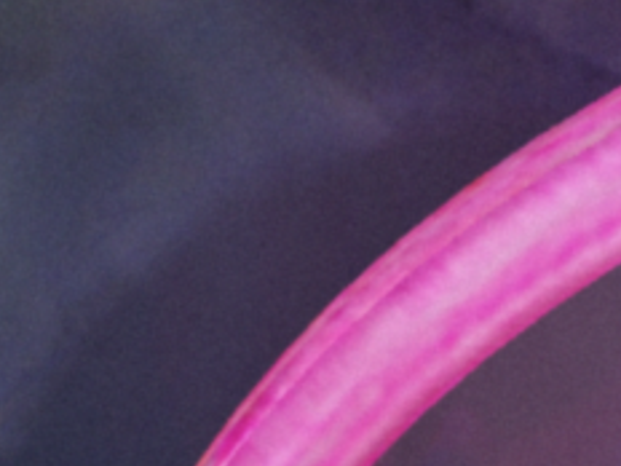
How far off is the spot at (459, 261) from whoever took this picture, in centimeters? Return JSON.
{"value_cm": 17.8}
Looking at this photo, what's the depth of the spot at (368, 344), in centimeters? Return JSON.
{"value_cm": 18.4}
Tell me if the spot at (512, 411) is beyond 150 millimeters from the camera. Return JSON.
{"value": true}
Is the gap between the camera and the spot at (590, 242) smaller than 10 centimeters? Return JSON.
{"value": false}
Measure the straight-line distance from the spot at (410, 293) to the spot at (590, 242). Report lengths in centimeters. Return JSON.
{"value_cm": 2.3}
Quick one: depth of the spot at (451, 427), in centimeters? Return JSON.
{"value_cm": 31.3}
